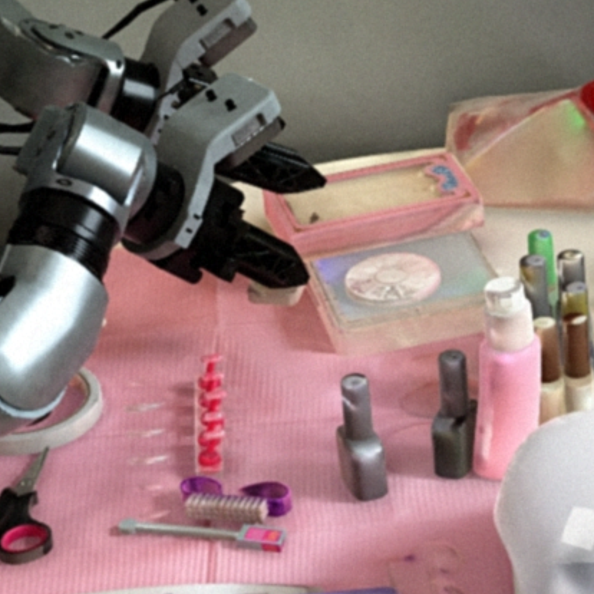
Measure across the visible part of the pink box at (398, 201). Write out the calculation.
Real size ~ 13.0 cm
Opposite edges: (271, 227), (474, 186)
Size in the image = sqrt((474 - 271)**2 + (227 - 186)**2) = 207 px
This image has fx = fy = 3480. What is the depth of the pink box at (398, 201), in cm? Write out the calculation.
Depth = focal length * real size / size in the image = 3480 * 13.0 / 207 = 218.6 cm
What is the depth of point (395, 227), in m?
2.164
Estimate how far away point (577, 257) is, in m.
2.037
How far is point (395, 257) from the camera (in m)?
2.141
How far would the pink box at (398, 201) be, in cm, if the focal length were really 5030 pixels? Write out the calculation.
Depth = focal length * real size / size in the image = 5030 * 13.0 / 207 = 315.9 cm
